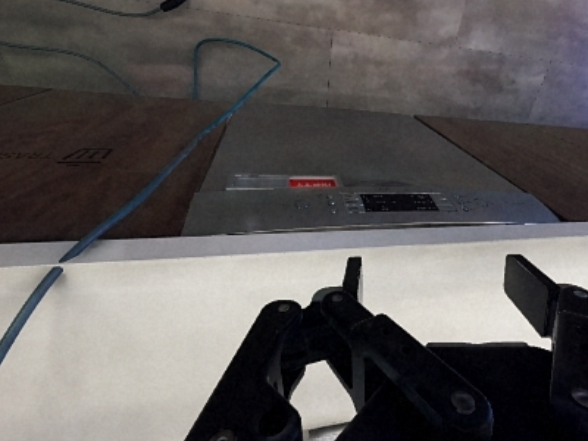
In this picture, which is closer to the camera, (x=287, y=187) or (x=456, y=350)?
(x=456, y=350)

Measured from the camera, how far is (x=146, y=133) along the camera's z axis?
0.721 m

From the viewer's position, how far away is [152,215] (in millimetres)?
454

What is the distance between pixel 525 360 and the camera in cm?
7.1

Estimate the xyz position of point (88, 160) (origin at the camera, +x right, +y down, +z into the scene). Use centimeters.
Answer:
(-32.1, -10.6, 59.0)

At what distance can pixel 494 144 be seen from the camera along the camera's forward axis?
766 mm

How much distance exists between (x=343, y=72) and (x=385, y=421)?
1130mm

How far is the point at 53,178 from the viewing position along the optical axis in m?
0.533

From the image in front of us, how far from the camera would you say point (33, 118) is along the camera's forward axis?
75.9 centimetres

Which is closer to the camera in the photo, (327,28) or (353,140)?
(353,140)

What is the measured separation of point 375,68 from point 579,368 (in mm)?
1148

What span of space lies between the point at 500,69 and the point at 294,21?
814mm

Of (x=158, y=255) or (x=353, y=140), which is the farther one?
(x=353, y=140)

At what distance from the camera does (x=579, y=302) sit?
3.32 inches

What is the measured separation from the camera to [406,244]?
36.7cm

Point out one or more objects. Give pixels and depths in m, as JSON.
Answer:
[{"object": "dirty sign", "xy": [249, 181], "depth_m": 0.488}, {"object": "dishwasher door", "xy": [412, 191], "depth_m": 0.455}]

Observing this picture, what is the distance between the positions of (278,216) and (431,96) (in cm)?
99.1

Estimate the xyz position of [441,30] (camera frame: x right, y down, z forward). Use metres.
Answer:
(0.535, -0.687, 0.934)
